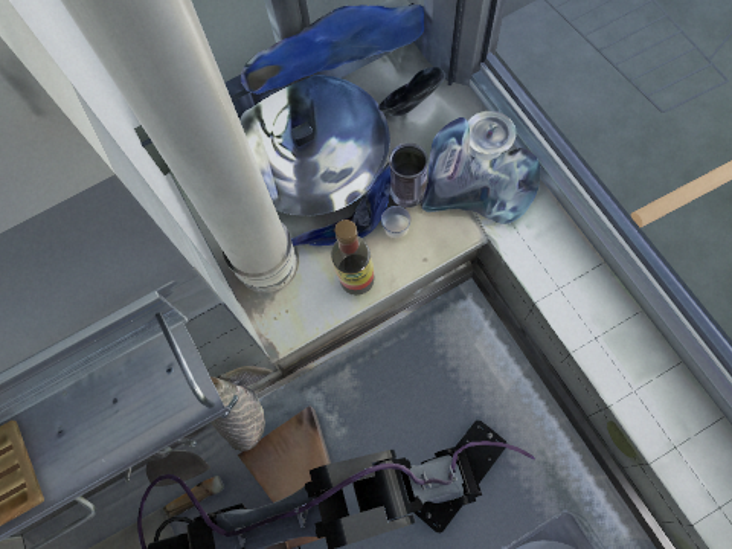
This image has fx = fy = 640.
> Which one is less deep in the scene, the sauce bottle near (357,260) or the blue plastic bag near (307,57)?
sauce bottle
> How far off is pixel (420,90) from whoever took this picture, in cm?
113.6
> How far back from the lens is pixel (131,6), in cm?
51.1
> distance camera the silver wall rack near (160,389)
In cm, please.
72.3
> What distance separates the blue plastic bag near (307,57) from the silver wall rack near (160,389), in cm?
65.4
